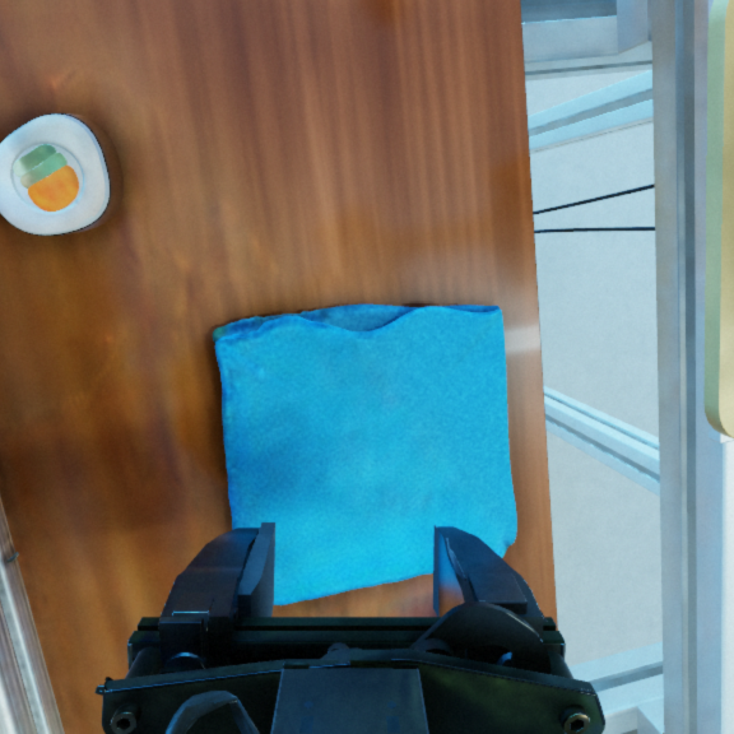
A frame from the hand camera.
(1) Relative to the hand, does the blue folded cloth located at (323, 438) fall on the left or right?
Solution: left
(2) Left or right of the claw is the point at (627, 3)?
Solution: right
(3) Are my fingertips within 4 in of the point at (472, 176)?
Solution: no
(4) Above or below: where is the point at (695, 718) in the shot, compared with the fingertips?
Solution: below
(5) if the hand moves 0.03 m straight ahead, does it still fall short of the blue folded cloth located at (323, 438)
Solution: yes
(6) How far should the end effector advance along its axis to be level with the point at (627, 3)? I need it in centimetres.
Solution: ~7.9 cm
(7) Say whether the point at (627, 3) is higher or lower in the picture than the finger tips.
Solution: higher
